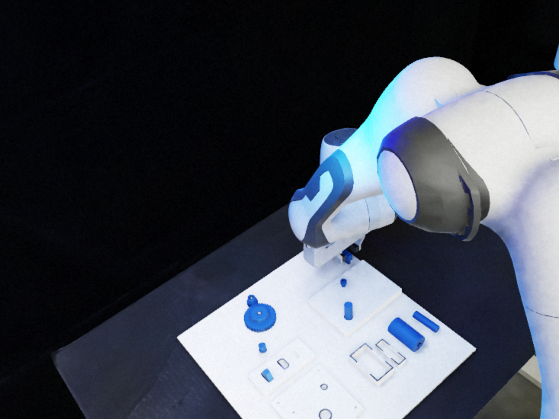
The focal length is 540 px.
Operator: Give the depth of the large blue gear seen at (x=266, y=324) relative to the camera.
Robot: 1019 millimetres
Operator: Tell me the distance between the camera and the large blue cylinder seen at (x=405, y=335).
Robot: 950 millimetres
Operator: How far would I have to move to get from the large blue gear seen at (x=266, y=324) to point (x=434, y=268) in a straight line?
Robot: 358 millimetres
